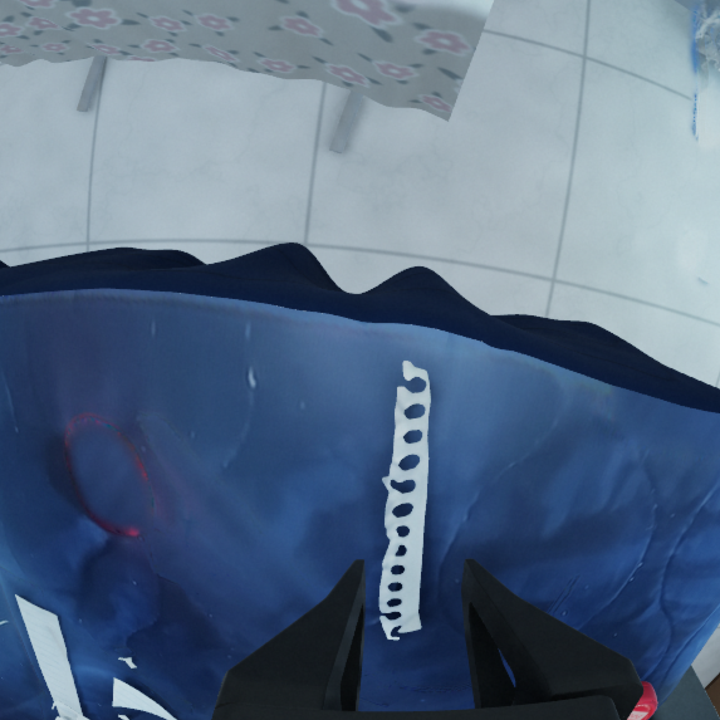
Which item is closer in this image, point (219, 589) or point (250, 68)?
point (219, 589)

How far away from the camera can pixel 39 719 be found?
23.6 centimetres

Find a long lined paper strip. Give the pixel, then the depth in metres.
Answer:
(40,620), 0.194 metres

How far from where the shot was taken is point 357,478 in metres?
0.165

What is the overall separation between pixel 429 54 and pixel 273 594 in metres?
0.478

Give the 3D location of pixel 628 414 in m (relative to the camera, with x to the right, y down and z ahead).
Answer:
(0.099, 0.017, 0.154)

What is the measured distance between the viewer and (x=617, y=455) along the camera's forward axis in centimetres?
15.7

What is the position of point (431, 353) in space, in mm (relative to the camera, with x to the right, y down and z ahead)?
(23, -2, 153)

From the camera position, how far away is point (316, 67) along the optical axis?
551 mm

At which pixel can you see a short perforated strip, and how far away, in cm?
[420,498], 16.0 cm

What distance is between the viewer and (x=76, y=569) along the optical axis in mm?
183

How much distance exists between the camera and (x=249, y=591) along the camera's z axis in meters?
0.179

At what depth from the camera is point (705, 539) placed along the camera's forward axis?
164 mm

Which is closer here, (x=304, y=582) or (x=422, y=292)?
(x=304, y=582)

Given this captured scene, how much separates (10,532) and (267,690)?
19.9 cm

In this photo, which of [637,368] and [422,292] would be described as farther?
[422,292]

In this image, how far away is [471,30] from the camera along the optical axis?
33.1cm

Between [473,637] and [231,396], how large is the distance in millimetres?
109

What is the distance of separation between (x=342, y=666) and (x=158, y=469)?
112 millimetres
